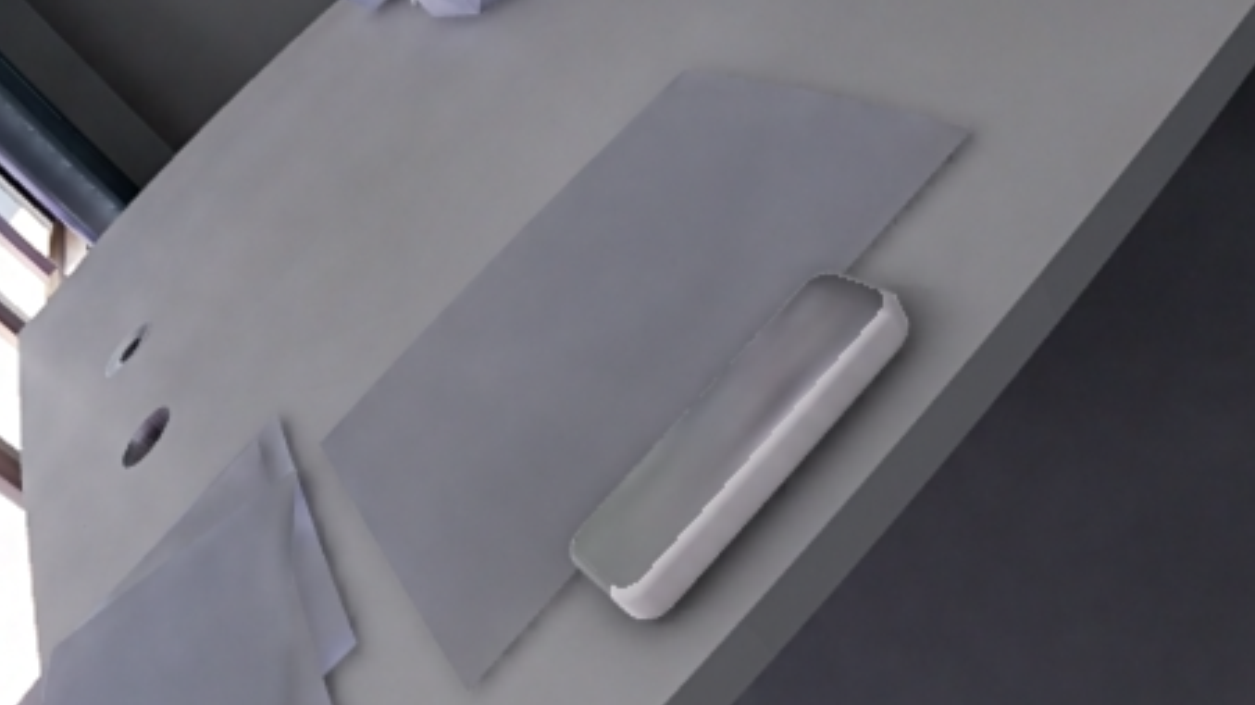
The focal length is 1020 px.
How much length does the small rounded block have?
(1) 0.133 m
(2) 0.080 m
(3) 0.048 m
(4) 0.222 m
(1) 0.133 m

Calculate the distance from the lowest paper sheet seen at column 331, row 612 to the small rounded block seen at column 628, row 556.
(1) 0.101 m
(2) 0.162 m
(2) 0.162 m

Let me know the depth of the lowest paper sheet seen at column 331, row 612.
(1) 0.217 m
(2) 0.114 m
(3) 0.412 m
(3) 0.412 m

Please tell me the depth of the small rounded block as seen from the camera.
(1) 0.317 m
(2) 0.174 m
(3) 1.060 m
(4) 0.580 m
(1) 0.317 m

